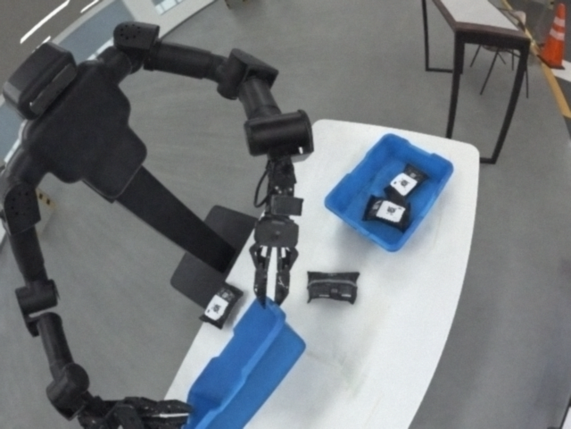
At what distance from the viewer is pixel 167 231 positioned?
932 mm

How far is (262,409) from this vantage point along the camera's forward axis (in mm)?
526

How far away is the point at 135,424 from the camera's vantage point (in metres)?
0.36

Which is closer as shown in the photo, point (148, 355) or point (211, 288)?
point (211, 288)

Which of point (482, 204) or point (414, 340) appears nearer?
point (414, 340)

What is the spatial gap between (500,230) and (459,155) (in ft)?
2.94

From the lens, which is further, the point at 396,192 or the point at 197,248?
the point at 197,248

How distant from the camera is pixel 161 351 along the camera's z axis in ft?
4.92

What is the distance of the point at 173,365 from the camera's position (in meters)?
1.43

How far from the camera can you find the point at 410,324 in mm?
526

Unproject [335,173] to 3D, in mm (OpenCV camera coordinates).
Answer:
(157, -129, 815)

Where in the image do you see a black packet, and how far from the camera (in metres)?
[349,287], 0.597 metres

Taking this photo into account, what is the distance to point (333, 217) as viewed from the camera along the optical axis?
740mm

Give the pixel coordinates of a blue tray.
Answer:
(273, 341)

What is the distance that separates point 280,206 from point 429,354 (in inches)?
18.94

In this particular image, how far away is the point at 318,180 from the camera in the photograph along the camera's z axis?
82.3cm

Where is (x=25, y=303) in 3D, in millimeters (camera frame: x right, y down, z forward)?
(-660, 225, 403)

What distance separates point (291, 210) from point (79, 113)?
49.2cm

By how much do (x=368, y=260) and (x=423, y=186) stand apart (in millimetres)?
276
